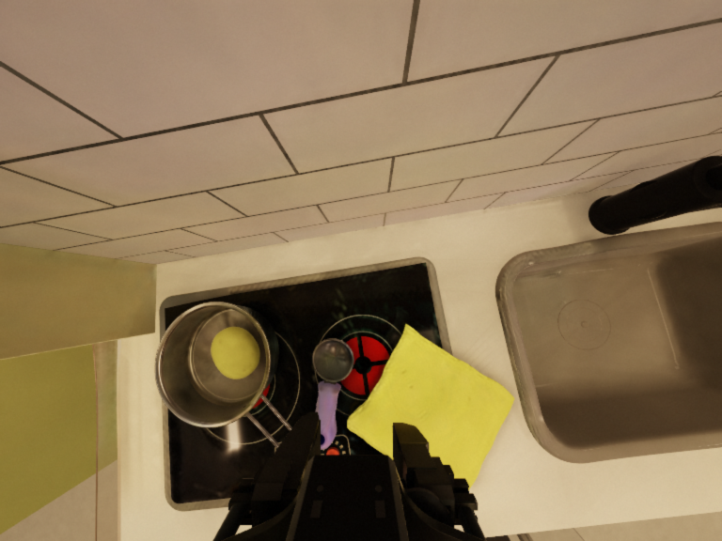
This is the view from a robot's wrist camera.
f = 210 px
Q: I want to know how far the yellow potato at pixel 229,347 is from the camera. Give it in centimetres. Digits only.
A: 17.2
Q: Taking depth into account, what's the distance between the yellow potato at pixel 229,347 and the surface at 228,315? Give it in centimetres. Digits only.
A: 4.7
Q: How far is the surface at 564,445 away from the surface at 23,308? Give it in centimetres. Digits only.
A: 40.9
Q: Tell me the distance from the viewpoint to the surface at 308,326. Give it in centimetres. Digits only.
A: 20.5
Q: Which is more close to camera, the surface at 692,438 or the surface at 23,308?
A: surface at 23,308
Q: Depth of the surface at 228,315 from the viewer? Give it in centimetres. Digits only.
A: 20.9
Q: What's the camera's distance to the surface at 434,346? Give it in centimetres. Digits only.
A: 18.7
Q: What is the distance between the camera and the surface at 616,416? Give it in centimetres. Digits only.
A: 20.2
